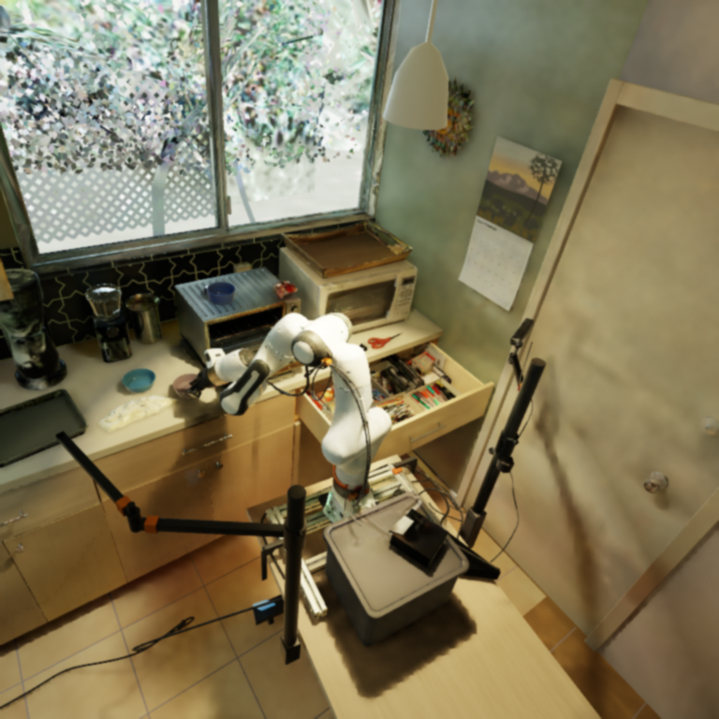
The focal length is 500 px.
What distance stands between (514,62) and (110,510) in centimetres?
218.1

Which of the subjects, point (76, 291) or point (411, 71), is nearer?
point (411, 71)

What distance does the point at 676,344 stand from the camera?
160.7cm

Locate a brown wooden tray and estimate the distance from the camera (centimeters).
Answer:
(339, 256), 230.5 centimeters

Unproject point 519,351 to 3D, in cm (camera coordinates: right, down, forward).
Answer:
(67.4, -3.4, 210.8)

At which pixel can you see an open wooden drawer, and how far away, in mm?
(449, 410), 2156 mm

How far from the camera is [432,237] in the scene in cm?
235.6

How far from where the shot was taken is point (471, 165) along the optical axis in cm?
205.3

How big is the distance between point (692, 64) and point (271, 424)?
1829mm

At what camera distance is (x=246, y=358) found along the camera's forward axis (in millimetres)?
1620

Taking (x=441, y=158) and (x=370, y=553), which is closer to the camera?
(x=370, y=553)

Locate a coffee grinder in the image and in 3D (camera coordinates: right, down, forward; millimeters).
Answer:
(107,301), at (-953, -218, 1887)

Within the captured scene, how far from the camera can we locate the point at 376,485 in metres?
1.863

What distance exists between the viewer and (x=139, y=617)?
7.022 ft

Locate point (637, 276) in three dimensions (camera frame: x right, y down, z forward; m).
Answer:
(0.916, -0.273, 1.648)

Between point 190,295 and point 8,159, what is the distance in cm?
72.2

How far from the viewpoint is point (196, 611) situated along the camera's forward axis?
86.02 inches

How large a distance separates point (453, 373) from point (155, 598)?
5.561ft

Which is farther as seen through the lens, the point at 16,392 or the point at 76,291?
the point at 76,291

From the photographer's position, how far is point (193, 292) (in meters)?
2.020
